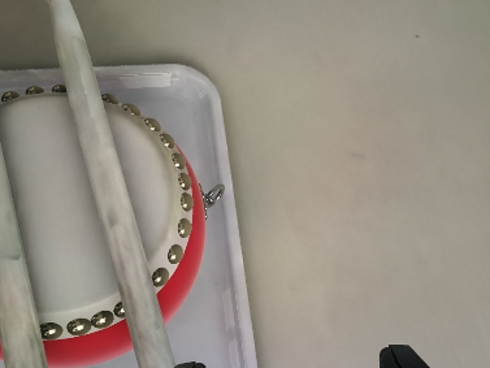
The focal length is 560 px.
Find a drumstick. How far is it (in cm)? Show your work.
Pixel: (117, 230)
Opposite edges: (92, 191), (124, 182)
Span in the image = sqrt((124 - 92)^2 + (191 - 182)^2) = 33 px
True span ≈ 1.4 cm
Distance = focal length * true span / span in the image = 560 * 1.4 / 33 = 23.8 cm
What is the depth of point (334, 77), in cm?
43.4
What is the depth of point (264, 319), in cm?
36.2
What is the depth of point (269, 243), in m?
0.38
